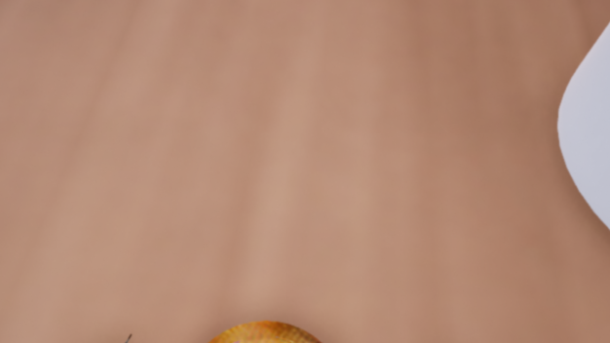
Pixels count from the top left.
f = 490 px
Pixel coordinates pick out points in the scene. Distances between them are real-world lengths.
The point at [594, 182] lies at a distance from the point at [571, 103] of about 1 inch.
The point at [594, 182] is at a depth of 5 inches.
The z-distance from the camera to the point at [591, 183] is 5 inches.
